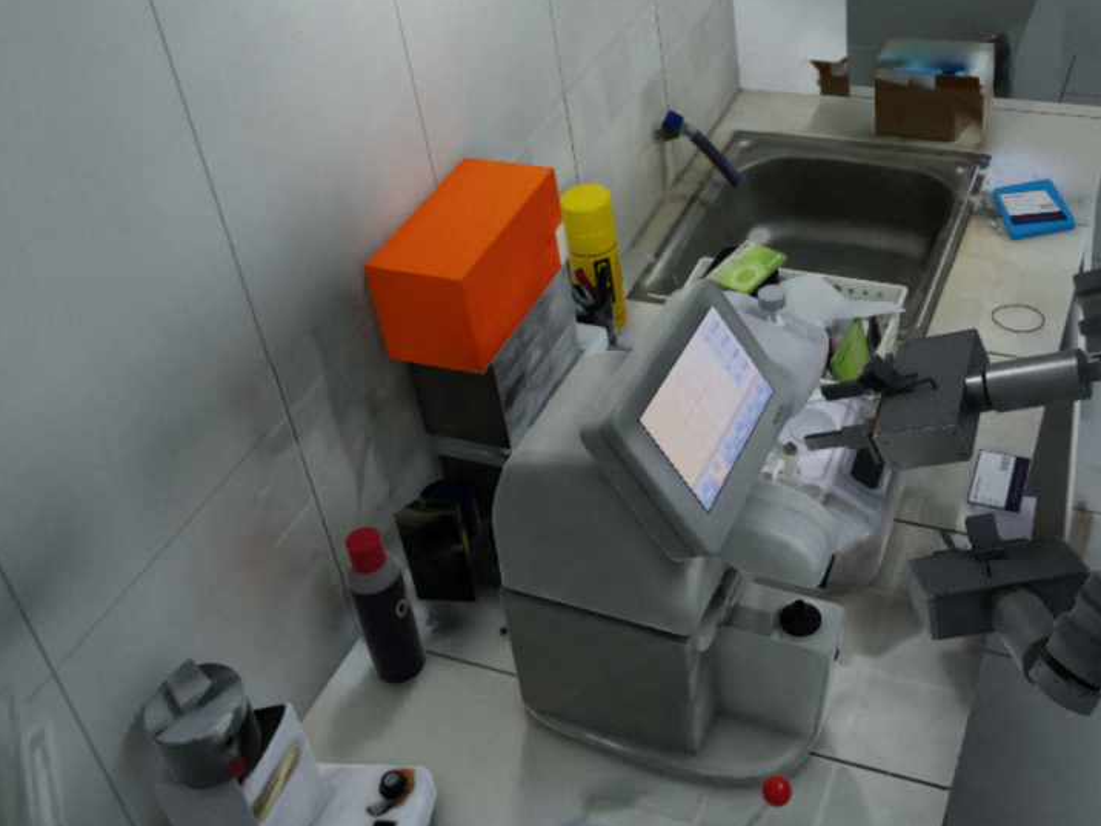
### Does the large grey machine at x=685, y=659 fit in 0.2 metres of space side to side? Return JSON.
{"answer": false}

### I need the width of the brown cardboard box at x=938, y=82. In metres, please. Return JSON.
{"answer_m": 0.18}

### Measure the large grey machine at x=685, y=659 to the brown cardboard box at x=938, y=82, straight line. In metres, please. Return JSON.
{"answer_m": 1.16}

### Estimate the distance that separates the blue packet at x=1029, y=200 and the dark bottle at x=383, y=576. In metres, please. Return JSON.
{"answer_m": 1.08}

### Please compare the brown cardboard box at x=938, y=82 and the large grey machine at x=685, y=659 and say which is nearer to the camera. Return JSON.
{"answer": "large grey machine"}

